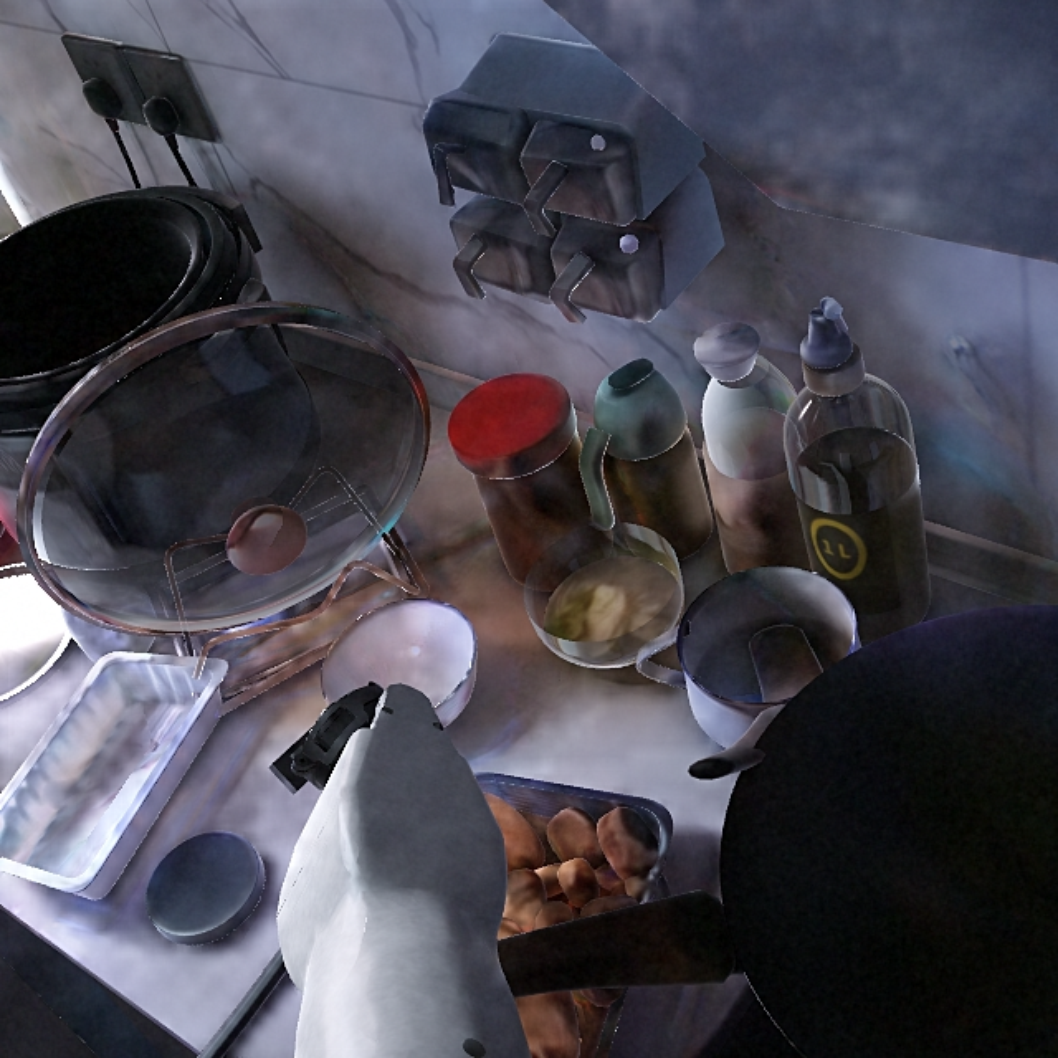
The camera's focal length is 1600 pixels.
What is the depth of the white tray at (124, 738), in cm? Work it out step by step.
Real span ≈ 21.6 cm
Edge pixels: (31, 880), (174, 656)
Span in the image = √((174 − 31)² + (880 − 656)²) = 266 px
Distance = focal length × real span ÷ span in the image = 1600 × 21.6 ÷ 266 = 129.9 cm
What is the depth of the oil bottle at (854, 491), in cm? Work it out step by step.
Real span ≈ 8.6 cm
Edge pixels: (796, 502), (918, 481)
Span in the image = √((918 − 796)² + (502 − 481)²) = 124 px
Distance = focal length × real span ÷ span in the image = 1600 × 8.6 ÷ 124 = 111.0 cm
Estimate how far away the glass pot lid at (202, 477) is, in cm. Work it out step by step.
Real span ≈ 33.1 cm
Edge pixels: (26, 566), (416, 371)
Span in the image = √((416 − 26)² + (566 − 371)²) = 436 px
Distance = focal length × real span ÷ span in the image = 1600 × 33.1 ÷ 436 = 121.5 cm
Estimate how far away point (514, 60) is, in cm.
111.0
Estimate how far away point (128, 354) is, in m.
1.12
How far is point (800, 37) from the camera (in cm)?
65.4
